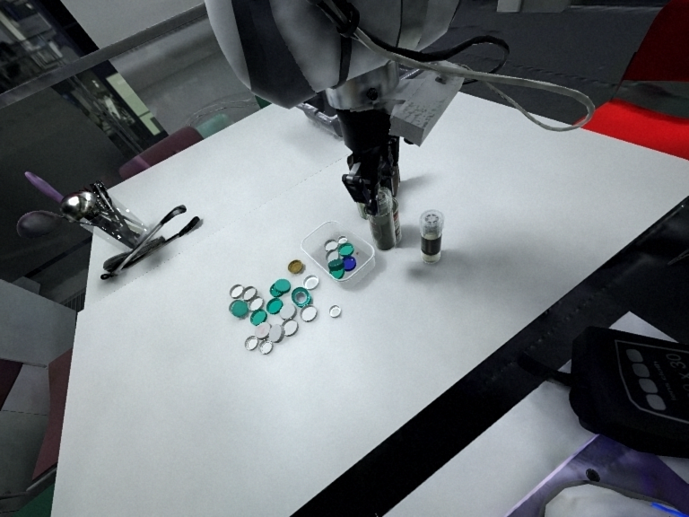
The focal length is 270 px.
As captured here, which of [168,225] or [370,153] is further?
[168,225]

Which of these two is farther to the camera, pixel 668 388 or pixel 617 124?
pixel 617 124

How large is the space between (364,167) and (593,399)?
435mm

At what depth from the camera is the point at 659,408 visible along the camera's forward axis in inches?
12.55

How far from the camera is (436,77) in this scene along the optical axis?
0.976 ft

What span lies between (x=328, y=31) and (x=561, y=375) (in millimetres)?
507

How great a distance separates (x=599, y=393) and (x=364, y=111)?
0.464 meters

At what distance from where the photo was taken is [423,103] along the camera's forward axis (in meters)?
0.275

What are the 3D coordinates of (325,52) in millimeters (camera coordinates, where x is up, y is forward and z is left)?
(132, 171, 12)

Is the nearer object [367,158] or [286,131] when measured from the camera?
[367,158]

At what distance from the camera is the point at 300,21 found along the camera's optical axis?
0.490 ft

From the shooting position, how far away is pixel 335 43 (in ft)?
0.553

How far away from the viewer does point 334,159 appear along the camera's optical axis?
95.9cm

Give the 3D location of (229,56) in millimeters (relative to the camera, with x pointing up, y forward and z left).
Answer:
(133, 175, 76)

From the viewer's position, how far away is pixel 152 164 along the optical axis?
4.632 ft

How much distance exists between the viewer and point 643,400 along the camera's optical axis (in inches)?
12.84

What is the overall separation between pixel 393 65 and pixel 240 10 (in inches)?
7.68
